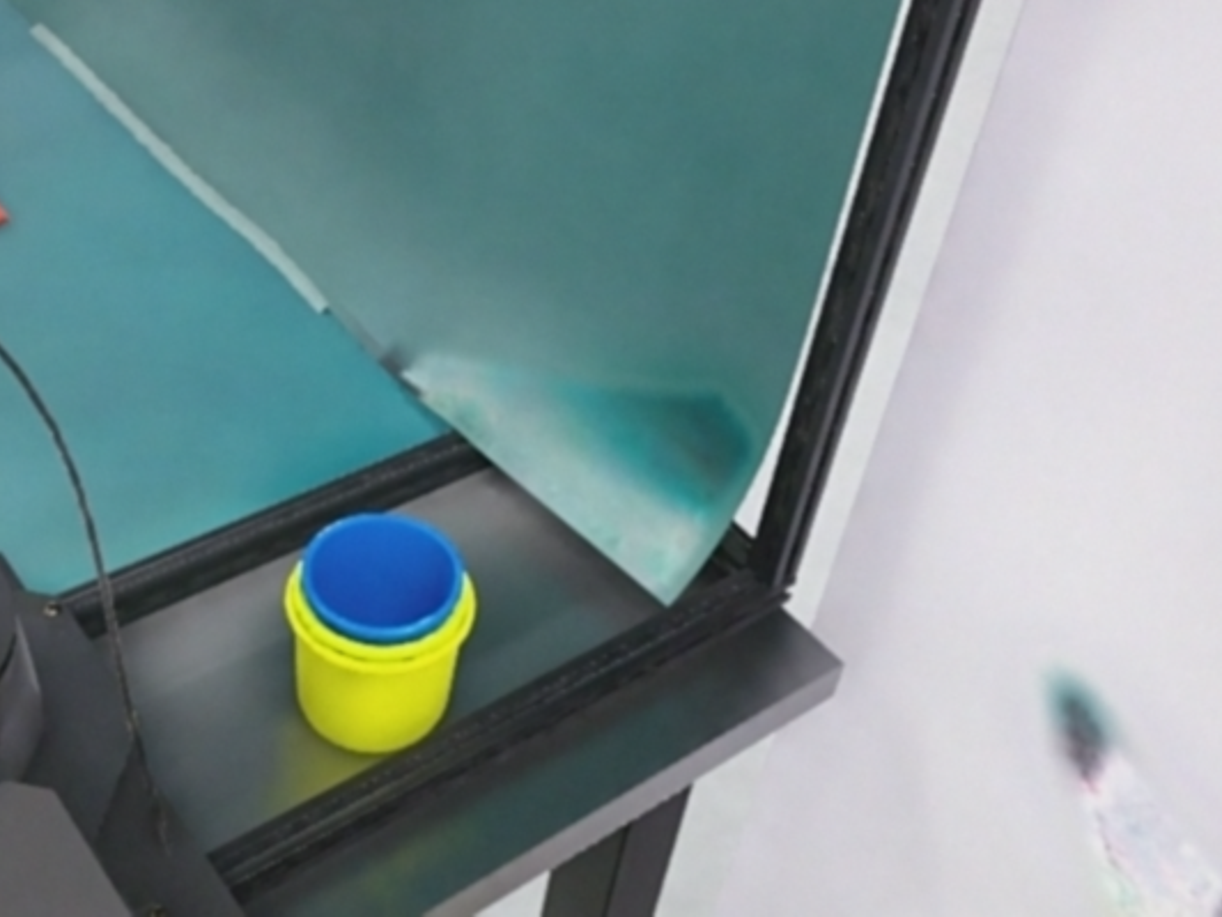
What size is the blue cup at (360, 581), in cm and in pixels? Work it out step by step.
True size ≈ 7.2 cm
Endpoints: (301, 581), (463, 581)
Size in the image = 463 - 301 = 162 px
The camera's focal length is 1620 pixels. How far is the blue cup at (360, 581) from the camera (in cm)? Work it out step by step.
Depth = focal length × true size / size in the image = 1620 × 7.2 / 162 = 72.0 cm
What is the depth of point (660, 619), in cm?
80.6
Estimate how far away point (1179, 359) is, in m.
0.660
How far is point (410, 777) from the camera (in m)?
0.717
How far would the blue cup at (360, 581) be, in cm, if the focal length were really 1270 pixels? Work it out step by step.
Depth = focal length × true size / size in the image = 1270 × 7.2 / 162 = 56.4 cm
